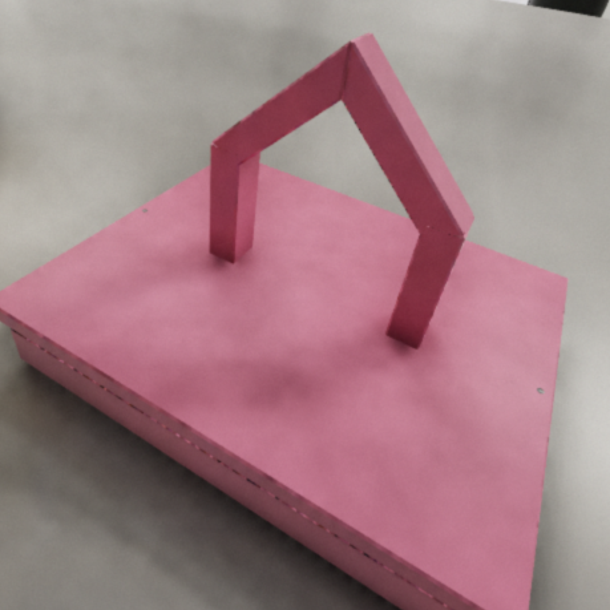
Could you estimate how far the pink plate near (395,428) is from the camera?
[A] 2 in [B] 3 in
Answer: A
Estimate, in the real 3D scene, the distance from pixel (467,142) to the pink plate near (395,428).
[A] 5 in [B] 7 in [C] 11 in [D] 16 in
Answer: A
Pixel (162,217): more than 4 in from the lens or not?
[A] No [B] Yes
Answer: A
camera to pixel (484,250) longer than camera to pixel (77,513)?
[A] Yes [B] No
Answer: A
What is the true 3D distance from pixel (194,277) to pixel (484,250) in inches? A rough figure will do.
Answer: 2 in.
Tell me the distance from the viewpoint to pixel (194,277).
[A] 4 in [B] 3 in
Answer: B
